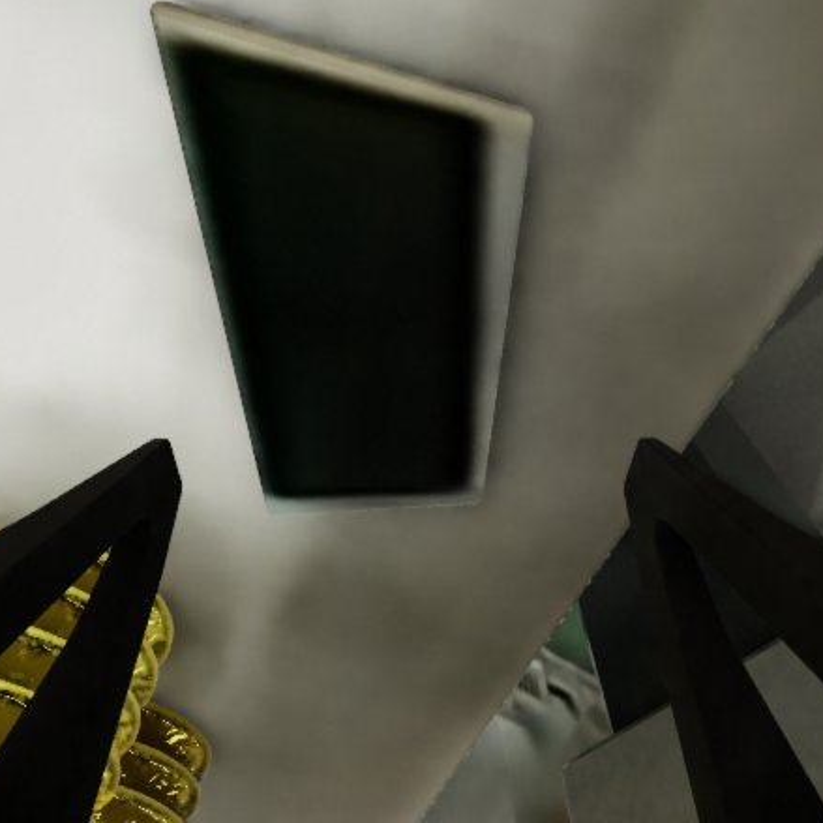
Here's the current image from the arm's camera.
Operator: How broad is the black phone near (387, 165)? Use centimetres. No need to be exact. Number only.
Robot: 8
Operator: How far does the camera sit from the black phone near (387, 165)? Use centimetres. No need to be exact. Number only.
Robot: 14
